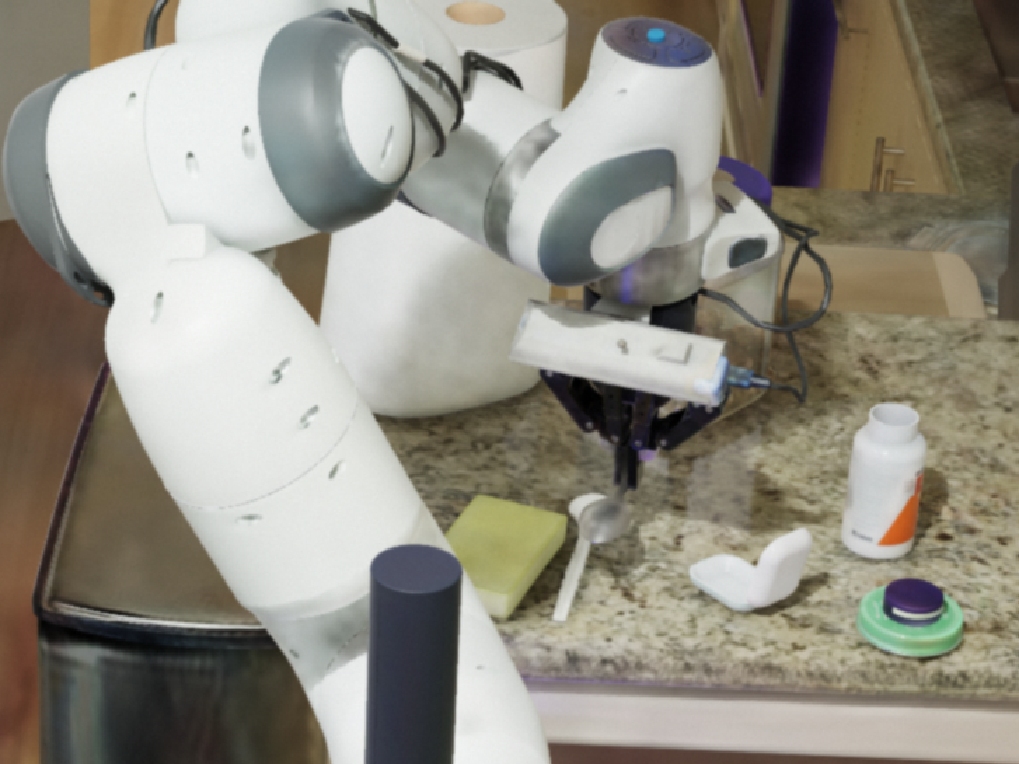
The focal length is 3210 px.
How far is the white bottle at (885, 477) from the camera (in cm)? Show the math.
Physical span ≈ 10.9 cm
Opposite edges: (874, 559), (896, 403)
Span in the image = sqrt((896 - 874)^2 + (559 - 403)^2) = 158 px
Depth = focal length * physical span / span in the image = 3210 * 10.9 / 158 = 221.4 cm
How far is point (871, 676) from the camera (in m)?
2.140
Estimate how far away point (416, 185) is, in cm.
198.2
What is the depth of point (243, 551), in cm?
162.5
